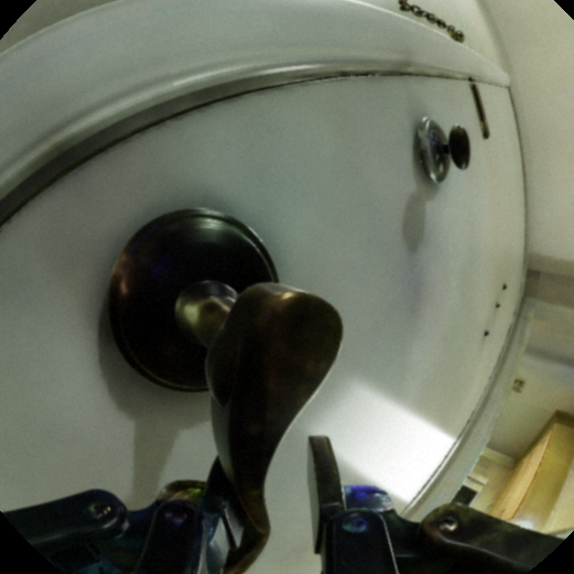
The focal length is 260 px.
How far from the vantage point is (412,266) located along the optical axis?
0.565 ft

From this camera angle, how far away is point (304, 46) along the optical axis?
0.078 metres

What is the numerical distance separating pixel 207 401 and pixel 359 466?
194mm

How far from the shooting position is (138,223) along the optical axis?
0.074 m

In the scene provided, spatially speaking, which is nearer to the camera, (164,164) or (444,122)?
(164,164)

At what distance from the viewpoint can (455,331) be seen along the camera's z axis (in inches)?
10.65

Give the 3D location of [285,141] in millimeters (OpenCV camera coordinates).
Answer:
(-1, -61, 97)

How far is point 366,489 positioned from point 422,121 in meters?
0.213

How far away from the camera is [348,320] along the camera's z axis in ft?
0.465

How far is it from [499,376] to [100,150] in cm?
124.7

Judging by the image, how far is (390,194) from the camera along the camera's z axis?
142 millimetres

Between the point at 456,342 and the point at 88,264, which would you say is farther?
the point at 456,342

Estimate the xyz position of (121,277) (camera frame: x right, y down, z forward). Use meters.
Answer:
(-0.050, -0.002, 0.067)

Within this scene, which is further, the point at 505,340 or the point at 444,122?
the point at 505,340

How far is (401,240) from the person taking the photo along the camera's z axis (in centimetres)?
15.8

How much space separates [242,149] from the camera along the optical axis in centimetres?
8.8

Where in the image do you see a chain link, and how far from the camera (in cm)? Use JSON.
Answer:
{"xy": [403, 1], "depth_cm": 10.0}

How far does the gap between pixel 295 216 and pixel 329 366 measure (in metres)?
0.075
